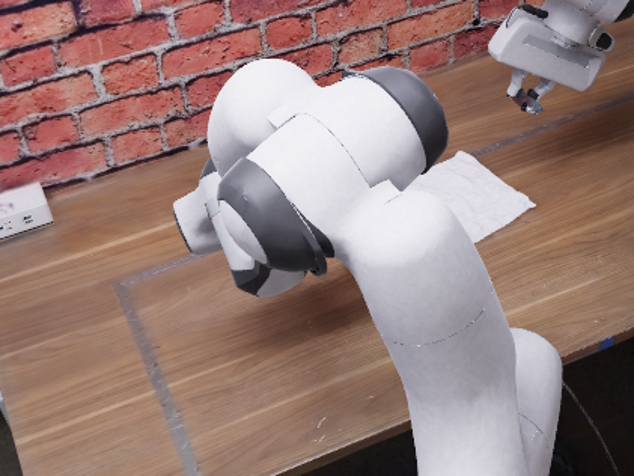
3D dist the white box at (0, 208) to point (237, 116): 1.01 m.
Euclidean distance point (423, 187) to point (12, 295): 0.71 m.
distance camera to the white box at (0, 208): 1.86 m.
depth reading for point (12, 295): 1.77 m.
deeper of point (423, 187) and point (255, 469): Point (423, 187).
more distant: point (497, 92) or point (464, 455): Point (497, 92).
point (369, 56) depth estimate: 2.03 m.
